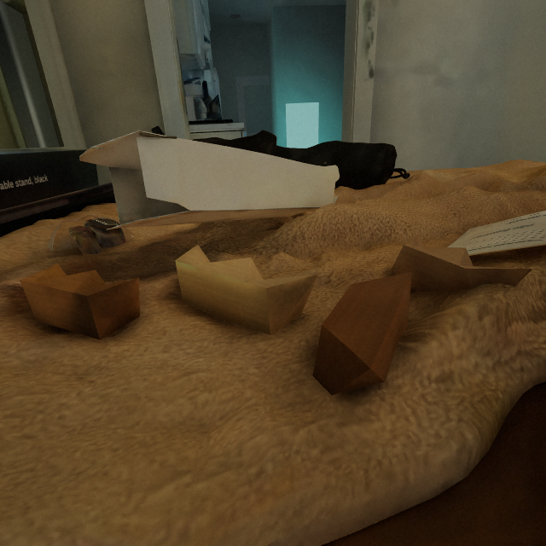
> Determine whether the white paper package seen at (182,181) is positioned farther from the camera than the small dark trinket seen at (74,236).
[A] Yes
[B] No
[B]
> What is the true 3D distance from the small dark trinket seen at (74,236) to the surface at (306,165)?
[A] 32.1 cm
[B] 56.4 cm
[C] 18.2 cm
[C]
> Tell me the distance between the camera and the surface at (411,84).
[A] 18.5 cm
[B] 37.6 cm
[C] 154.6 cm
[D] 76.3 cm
[C]
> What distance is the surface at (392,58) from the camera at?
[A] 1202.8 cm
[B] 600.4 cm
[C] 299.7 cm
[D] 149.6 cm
[D]
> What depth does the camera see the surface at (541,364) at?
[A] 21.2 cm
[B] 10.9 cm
[B]
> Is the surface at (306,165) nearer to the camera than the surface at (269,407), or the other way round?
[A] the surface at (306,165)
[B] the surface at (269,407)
[B]
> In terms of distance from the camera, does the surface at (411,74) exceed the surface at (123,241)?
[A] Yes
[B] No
[A]
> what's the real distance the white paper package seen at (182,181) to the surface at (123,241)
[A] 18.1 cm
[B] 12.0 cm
[B]
